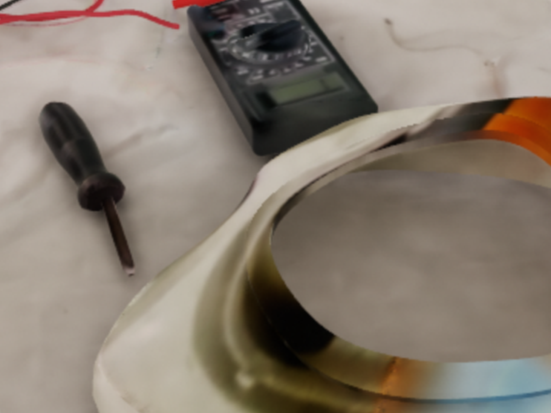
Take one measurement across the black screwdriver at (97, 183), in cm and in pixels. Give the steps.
Physical size: about 2.2 cm
Opposite edges: (76, 197), (113, 174)
Size in the image = sqrt((113 - 76)^2 + (197 - 174)^2) = 44 px
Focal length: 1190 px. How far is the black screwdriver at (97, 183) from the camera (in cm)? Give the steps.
Depth = focal length * physical size / size in the image = 1190 * 2.2 / 44 = 59.5 cm
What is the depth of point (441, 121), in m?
0.570
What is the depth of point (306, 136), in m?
0.643
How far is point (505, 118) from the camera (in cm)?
55.0
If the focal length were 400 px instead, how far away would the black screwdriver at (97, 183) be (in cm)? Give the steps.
Depth = focal length * physical size / size in the image = 400 * 2.2 / 44 = 20.0 cm
